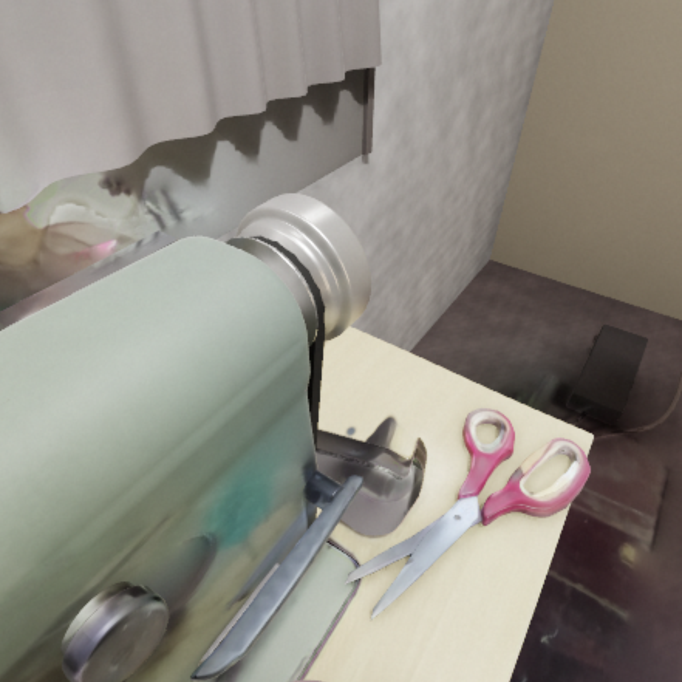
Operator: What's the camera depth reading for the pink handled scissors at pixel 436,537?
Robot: Approx. 32.9 cm
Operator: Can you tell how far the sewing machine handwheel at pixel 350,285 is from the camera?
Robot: Approx. 24.4 cm
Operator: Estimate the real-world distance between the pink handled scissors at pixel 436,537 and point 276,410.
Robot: Approx. 18.4 cm
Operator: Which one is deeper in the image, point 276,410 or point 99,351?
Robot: Point 276,410
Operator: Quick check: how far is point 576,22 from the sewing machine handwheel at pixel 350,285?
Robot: Approx. 178.5 cm
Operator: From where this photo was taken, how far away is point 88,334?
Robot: Approx. 16.6 cm
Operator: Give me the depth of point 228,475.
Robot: Approx. 20.6 cm
